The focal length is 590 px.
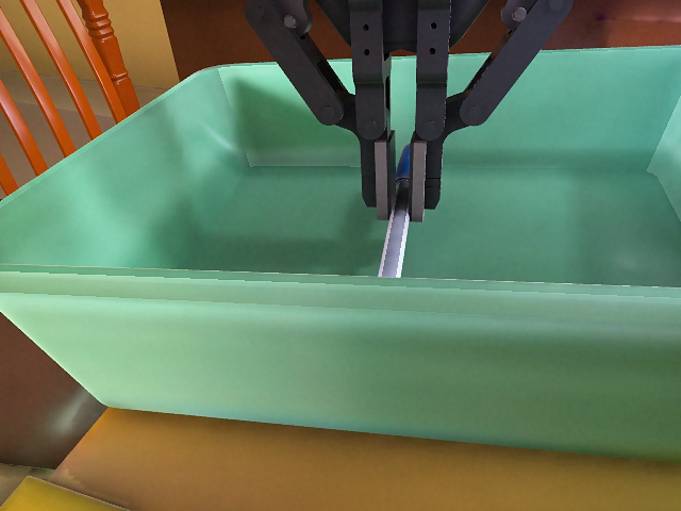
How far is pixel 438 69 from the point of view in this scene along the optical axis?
0.748ft

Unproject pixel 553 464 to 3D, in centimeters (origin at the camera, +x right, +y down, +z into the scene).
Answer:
(6.7, 6.5, 18.3)

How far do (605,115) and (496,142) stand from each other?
5.9 cm

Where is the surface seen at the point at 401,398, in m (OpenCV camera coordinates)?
(0.018, 0.043, 0.175)

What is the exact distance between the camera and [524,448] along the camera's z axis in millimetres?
189

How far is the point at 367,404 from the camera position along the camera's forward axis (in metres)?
0.181

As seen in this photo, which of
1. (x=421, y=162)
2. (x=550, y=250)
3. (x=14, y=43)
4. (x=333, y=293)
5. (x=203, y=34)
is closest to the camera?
(x=333, y=293)

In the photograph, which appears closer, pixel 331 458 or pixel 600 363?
pixel 600 363

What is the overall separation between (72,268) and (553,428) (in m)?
0.142

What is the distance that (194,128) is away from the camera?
327 mm

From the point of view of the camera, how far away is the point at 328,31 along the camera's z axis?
48.66 inches

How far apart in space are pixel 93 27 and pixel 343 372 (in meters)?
1.040

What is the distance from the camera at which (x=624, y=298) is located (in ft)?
0.410

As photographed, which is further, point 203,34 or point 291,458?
point 203,34

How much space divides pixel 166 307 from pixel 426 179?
5.42 inches

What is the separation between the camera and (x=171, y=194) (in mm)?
293

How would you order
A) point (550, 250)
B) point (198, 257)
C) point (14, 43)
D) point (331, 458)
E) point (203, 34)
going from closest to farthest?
point (331, 458)
point (550, 250)
point (198, 257)
point (14, 43)
point (203, 34)

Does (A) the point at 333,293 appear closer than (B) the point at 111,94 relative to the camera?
Yes

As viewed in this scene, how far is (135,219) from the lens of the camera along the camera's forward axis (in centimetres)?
26.3

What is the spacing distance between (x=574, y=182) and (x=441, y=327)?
210 millimetres

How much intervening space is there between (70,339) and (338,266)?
0.417ft

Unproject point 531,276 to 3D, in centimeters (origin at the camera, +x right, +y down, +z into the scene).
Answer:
(8.4, 0.9, 25.7)

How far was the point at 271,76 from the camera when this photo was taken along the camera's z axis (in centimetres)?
35.4
